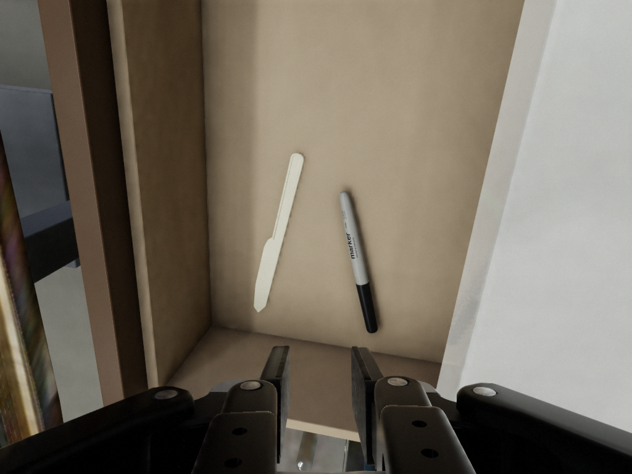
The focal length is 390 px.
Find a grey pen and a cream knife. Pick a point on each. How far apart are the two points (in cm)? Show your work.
Grey pen: pixel (369, 321), depth ~ 35.8 cm
Cream knife: pixel (281, 219), depth ~ 35.0 cm
Gap in the image plane ~ 12.3 cm
Depth gap = 35.8 - 35.0 = 0.8 cm
Straight-line distance = sqrt(gap in the image plane**2 + depth gap**2) = sqrt(12.3**2 + 0.8**2) = 12.3 cm
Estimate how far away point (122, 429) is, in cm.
7.5
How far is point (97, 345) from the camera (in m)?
0.27
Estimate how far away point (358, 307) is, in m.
0.37
